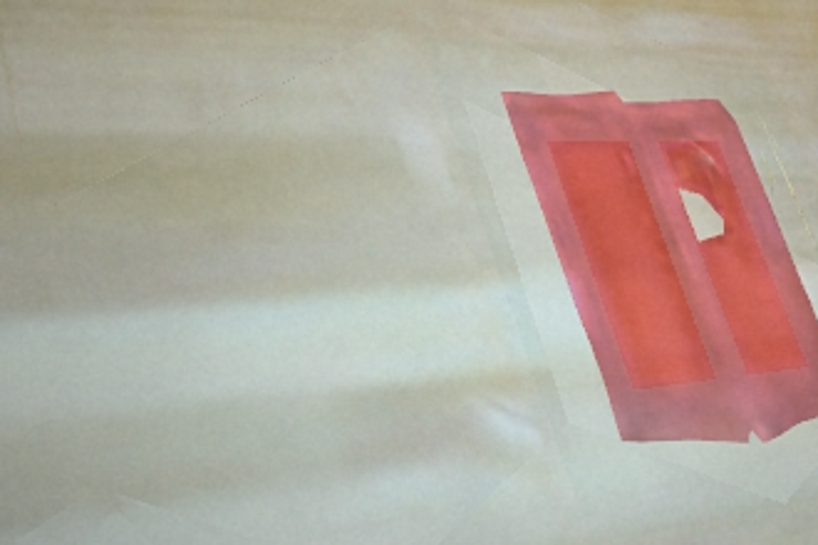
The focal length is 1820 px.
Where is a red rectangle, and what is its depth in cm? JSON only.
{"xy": [645, 345], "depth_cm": 72.5}
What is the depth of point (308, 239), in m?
0.654
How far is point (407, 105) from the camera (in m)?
0.719
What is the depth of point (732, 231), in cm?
79.3
